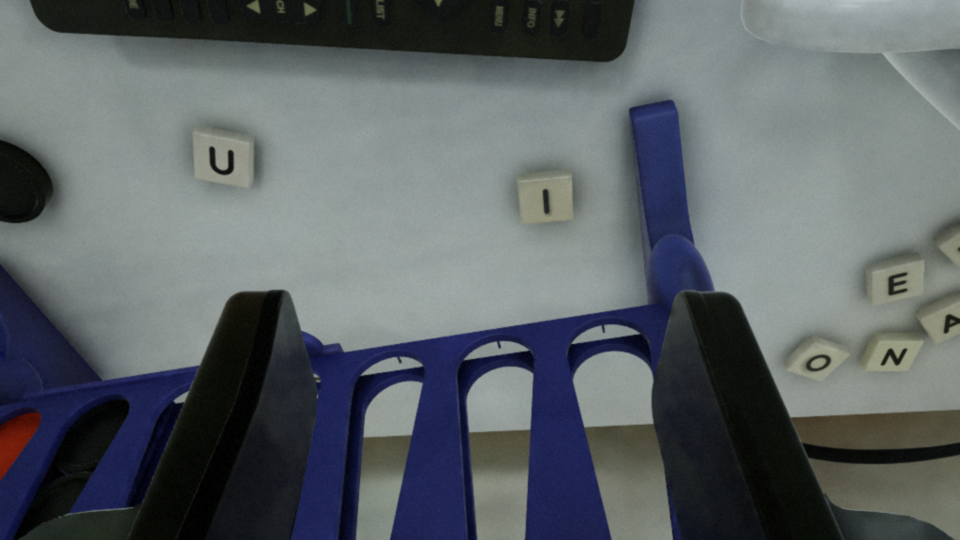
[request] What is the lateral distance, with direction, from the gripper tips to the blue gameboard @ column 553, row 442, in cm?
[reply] 1.9 right
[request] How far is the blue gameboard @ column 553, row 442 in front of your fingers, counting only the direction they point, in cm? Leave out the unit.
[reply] 4.7
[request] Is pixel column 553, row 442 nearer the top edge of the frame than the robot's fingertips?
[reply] Nope.
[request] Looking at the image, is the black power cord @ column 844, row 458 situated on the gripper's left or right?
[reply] right
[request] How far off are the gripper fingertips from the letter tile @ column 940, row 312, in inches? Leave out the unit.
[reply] 10.3
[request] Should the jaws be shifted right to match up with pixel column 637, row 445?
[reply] Yep.
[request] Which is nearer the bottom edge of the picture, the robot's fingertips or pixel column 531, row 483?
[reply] Pixel column 531, row 483.
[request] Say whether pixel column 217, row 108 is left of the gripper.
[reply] Yep.
